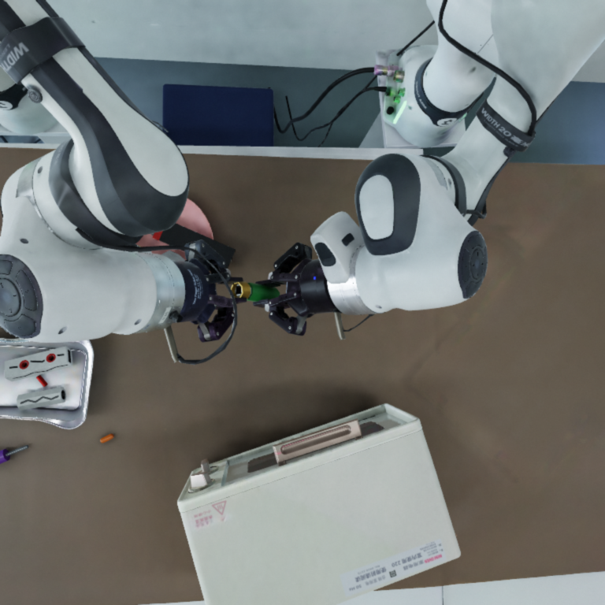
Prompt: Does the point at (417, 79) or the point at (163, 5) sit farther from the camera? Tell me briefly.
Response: I'd go with the point at (163, 5).

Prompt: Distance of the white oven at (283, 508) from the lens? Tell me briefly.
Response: About 66.9cm from the camera.

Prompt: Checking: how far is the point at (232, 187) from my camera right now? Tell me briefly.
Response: Somewhere near 89.5cm.

